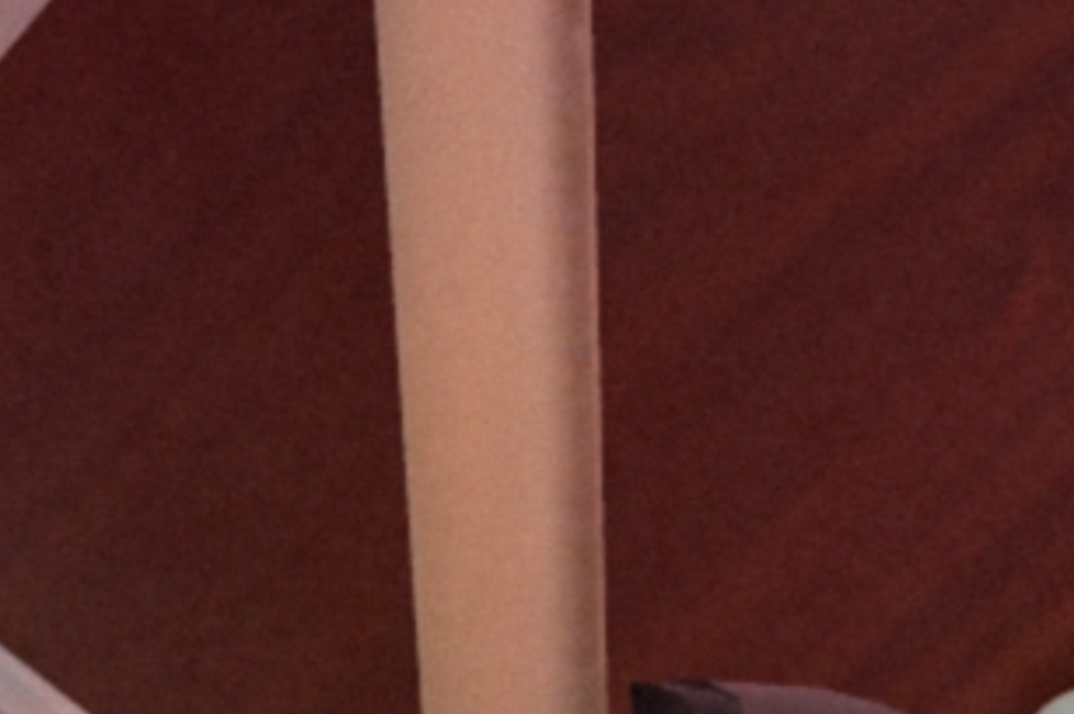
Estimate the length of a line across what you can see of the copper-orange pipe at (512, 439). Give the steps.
True size: about 1.5 cm
Endpoints: (406, 442), (601, 437)
Apparent size = sqrt((601 - 406)^2 + (442 - 437)^2) = 195 px
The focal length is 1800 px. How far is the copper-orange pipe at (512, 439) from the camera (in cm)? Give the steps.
Depth = focal length * true size / apparent size = 1800 * 1.5 / 195 = 13.8 cm
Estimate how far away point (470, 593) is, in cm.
13.8
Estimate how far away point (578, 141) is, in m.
0.128
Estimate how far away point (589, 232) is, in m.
0.132
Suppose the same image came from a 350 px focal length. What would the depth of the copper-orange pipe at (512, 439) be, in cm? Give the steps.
Depth = focal length * true size / apparent size = 350 * 1.5 / 195 = 2.7 cm
